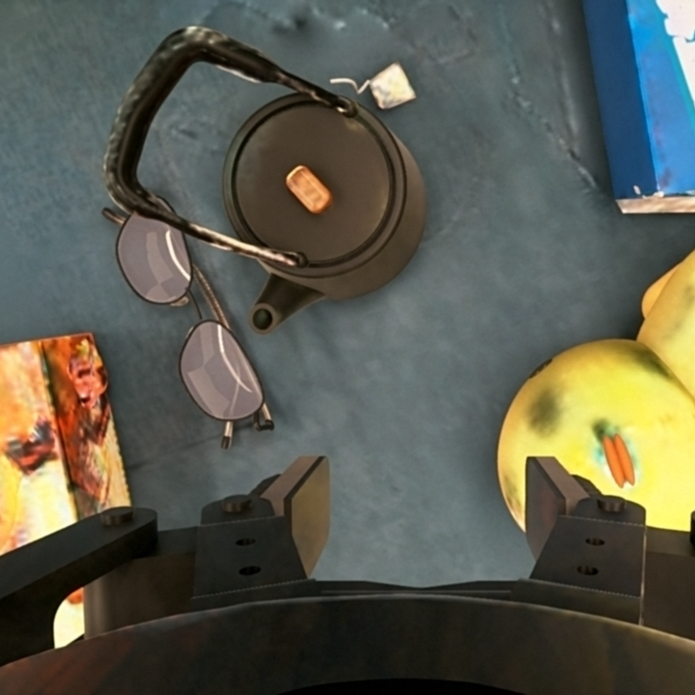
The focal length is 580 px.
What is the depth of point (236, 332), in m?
0.307
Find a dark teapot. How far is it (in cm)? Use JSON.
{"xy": [308, 280], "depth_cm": 25.7}
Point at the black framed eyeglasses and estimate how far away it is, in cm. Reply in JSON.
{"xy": [157, 274], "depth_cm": 28.9}
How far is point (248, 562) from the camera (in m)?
0.070
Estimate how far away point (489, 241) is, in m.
0.306
